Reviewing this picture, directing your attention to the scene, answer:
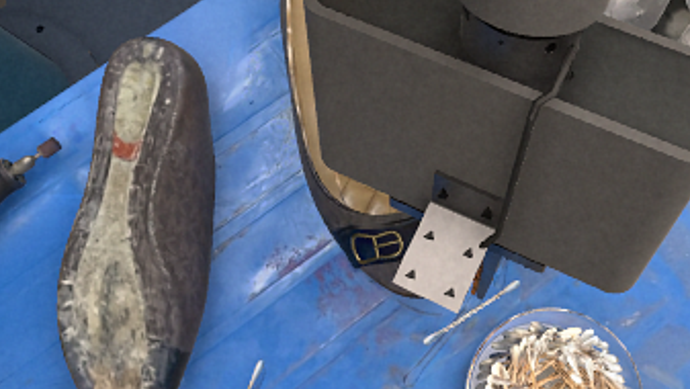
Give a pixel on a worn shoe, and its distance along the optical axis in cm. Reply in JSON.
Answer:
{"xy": [164, 228], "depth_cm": 42.9}

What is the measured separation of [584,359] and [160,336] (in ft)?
0.785

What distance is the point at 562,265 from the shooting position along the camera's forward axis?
0.252m

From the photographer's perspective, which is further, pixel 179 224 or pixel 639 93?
pixel 179 224

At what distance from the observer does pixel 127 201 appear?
0.429 metres

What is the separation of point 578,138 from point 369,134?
0.268 ft

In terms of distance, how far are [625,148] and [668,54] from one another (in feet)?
0.131

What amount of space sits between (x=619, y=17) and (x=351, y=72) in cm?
69.9

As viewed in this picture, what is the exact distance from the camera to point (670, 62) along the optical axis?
205 millimetres

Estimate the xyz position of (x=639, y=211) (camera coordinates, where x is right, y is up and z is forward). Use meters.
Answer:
(0.092, -0.005, 0.208)

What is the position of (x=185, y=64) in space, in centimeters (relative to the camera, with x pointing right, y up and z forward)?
(-9.4, 7.8, 43.8)

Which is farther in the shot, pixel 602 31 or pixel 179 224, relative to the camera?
pixel 179 224

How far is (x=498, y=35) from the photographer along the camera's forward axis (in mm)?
193

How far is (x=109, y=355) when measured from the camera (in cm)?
42.5

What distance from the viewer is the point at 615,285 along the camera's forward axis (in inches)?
9.65

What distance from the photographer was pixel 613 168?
0.659 feet

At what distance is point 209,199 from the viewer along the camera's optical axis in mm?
463
